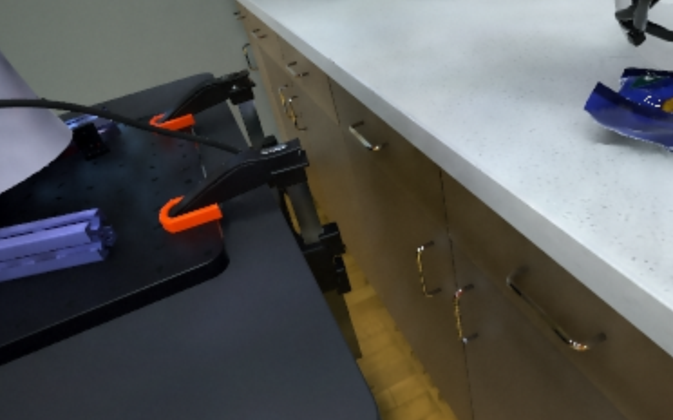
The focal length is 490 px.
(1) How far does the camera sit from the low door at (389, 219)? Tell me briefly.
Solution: The low door at (389, 219) sits about 36.4 inches away.
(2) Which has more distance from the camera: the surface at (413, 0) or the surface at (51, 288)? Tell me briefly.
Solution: It would be the surface at (413, 0).
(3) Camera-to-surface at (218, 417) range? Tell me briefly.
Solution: It's roughly 8.9 inches from the lens.
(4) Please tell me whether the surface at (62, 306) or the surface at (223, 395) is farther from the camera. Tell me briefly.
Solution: I'd go with the surface at (62, 306).
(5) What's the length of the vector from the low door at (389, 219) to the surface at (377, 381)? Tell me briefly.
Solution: The distance is about 22.0 inches.
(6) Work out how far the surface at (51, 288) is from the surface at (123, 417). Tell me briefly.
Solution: Around 4.6 inches, point to point.
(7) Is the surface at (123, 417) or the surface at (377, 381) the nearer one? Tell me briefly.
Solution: Pretty sure it's the surface at (123, 417).
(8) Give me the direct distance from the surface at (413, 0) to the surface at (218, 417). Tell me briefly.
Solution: I get 36.1 inches.
